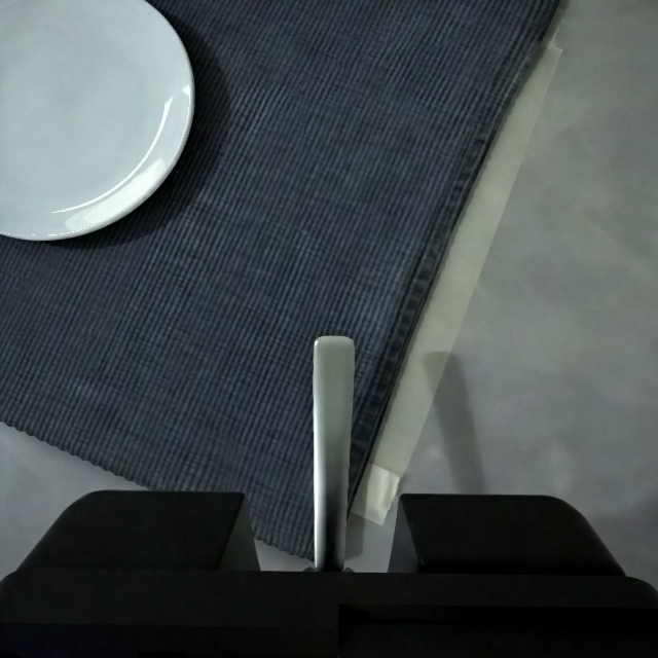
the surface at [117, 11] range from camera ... 22.5 cm
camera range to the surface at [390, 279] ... 20.8 cm
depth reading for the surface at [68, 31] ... 22.7 cm
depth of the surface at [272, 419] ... 20.3 cm
